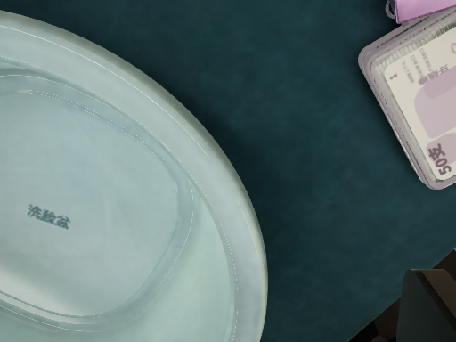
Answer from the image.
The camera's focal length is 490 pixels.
What left-right shift would put the TCP in line with the point at (332,293)? I need it in mm.
right by 76 millimeters

Horizontal alignment with the point at (171,275) requires moving which way, left or right?
left

In the wrist camera's image, what's the vertical gap between the point at (332,293) and the gripper's pointing direction? I need it in mm.
down by 123 millimeters

Distance, please: fingertips to the point at (304,83). I need it in mm.
186 millimeters

How far forward of the tool tip is the point at (332,293), along the tool axis? I need it in mm.
192 millimeters

